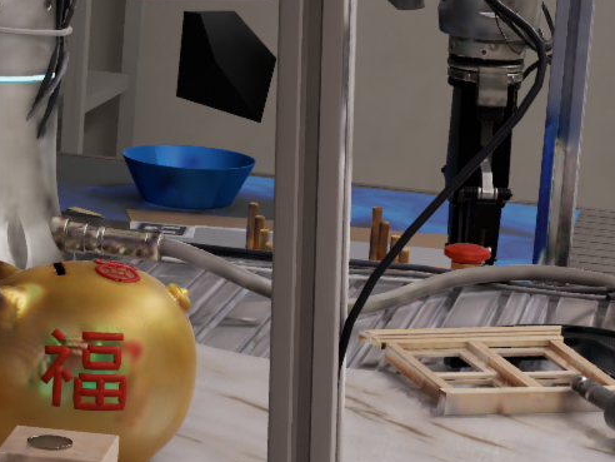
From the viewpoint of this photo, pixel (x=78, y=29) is 4.55 m away.
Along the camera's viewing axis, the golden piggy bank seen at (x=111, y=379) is 1.70 m out.
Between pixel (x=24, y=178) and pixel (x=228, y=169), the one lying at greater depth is pixel (x=228, y=169).
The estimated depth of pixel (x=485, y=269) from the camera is 2.34 m.
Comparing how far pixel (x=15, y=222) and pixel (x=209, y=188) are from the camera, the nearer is pixel (x=15, y=222).
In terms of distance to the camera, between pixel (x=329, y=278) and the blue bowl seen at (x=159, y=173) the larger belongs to the blue bowl seen at (x=159, y=173).
